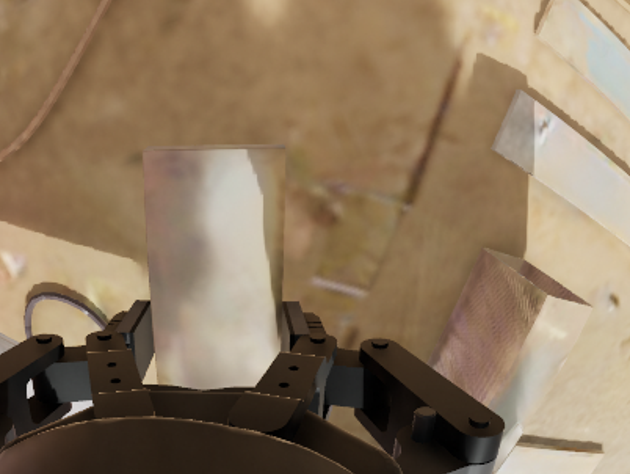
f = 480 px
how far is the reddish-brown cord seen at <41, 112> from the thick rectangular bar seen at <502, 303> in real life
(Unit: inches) 13.0 in
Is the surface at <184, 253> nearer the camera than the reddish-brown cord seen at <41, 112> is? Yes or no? Yes
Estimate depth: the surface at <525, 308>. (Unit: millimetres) 282 mm
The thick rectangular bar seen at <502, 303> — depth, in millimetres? 307 mm
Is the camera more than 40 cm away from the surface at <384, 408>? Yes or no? No
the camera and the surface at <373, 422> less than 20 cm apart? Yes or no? Yes
